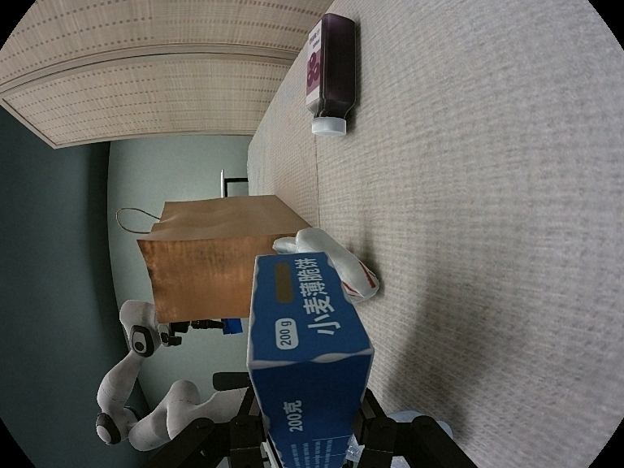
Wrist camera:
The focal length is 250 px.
(1) how much left or right till im lined up with the dark purple bottle near 329,34
[cm]
Solution: My estimate is 2 cm to the right.
(2) Looking down the gripper's axis, how far ahead of the tips is the brown paper bag near 226,244 in cm?
Solution: The brown paper bag near 226,244 is 22 cm ahead.
(3) In tool terms, how much left/right and up/down until the tool tip points at the brown paper bag near 226,244 in cm?
Solution: 12 cm to the left and 7 cm up in the gripper's frame.
(4) Along the approach axis only, how far from the fingertips to the dark purple bottle near 329,34 in cm?
Solution: Looks like 12 cm.
